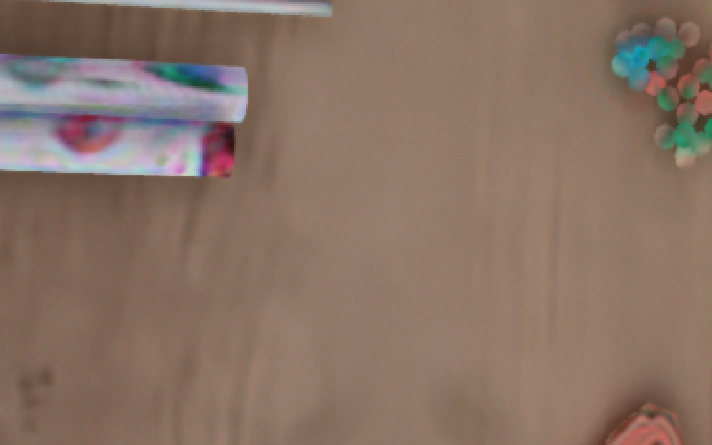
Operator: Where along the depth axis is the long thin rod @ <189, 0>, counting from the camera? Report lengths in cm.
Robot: 24.0 centimeters
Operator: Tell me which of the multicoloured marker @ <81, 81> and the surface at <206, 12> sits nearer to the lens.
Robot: The multicoloured marker @ <81, 81>
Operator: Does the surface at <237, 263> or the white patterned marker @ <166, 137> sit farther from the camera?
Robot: The surface at <237, 263>
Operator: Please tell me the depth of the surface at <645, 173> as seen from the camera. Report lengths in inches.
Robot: 11.2 inches
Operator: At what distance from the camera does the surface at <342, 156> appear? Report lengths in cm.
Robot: 25.8 centimeters
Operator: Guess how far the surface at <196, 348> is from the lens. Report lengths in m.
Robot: 0.251 meters
